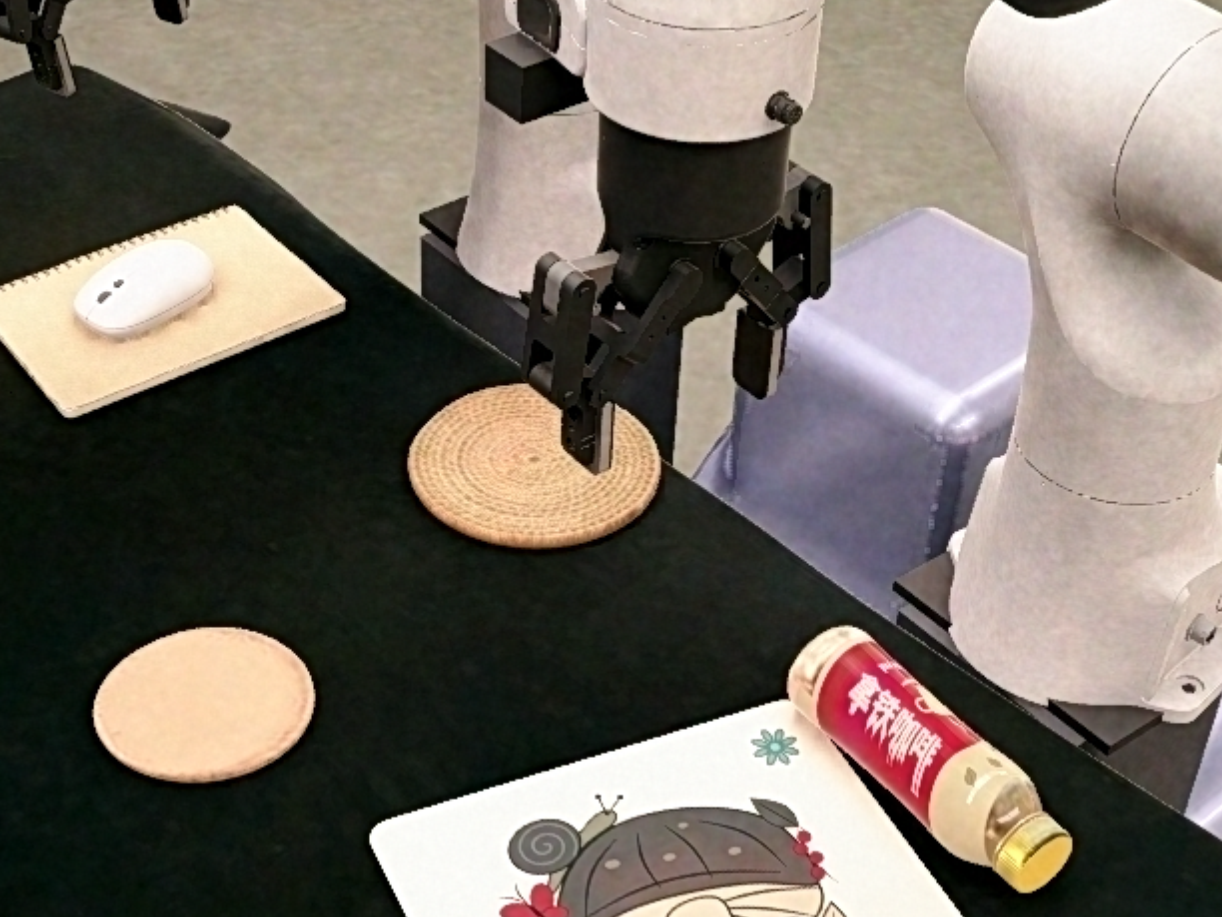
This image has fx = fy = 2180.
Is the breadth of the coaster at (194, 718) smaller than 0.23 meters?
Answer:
yes
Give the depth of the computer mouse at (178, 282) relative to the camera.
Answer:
~1.49 meters
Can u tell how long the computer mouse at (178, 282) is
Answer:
~0.10 meters
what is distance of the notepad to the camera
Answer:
~1.51 meters
